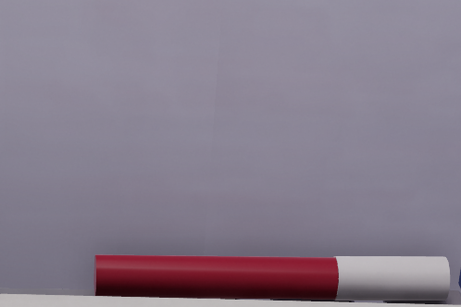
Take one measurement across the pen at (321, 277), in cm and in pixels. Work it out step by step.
Actual span ≈ 9.1 cm
Opposite edges: (93, 276), (449, 278)
Apparent span = √((449 - 93)² + (278 - 276)²) = 356 px
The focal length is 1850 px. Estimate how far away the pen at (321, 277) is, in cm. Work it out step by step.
Depth = focal length · actual span / apparent span = 1850 · 9.1 / 356 = 47.3 cm
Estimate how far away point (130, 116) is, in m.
0.490
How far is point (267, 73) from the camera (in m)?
0.488
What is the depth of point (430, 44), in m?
0.490
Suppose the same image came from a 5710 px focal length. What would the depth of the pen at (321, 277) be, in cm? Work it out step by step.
Depth = focal length · actual span / apparent span = 5710 · 9.1 / 356 = 146.0 cm
